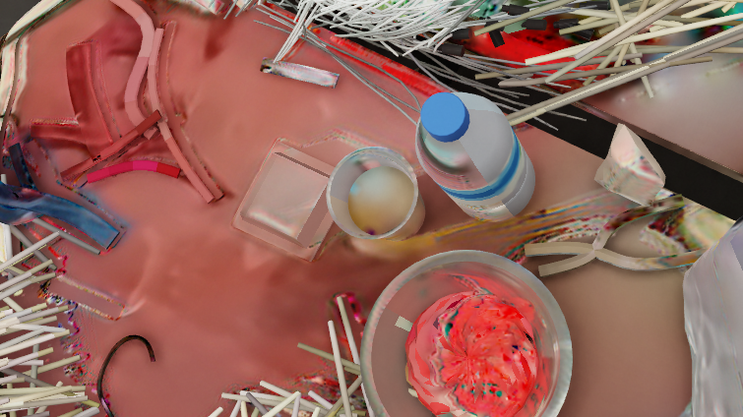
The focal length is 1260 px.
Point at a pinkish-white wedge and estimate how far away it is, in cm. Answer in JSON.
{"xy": [630, 162], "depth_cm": 92.1}
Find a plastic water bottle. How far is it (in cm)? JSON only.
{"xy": [494, 160], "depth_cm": 86.1}
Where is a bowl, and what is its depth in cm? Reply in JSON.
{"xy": [401, 299], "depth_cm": 98.3}
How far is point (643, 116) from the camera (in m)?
1.004
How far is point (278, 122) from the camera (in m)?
1.079
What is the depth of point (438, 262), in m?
0.974
